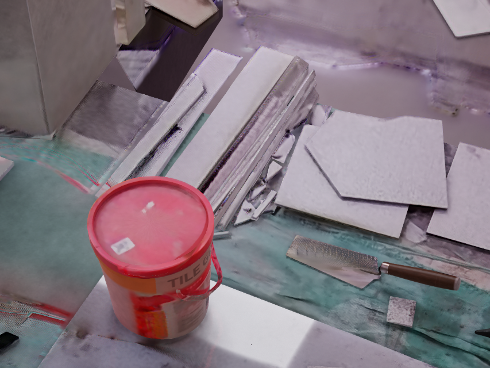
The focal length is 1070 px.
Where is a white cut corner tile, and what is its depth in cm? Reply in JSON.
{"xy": [402, 172], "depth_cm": 241.0}
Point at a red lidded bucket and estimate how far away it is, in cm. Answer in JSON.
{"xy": [154, 307], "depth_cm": 203.6}
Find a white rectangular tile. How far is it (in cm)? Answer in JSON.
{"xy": [373, 217], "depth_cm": 232.7}
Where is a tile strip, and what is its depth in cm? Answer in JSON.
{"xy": [212, 188], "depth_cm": 238.9}
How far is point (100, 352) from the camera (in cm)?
211.8
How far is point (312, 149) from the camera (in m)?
2.439
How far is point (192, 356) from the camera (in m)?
2.104
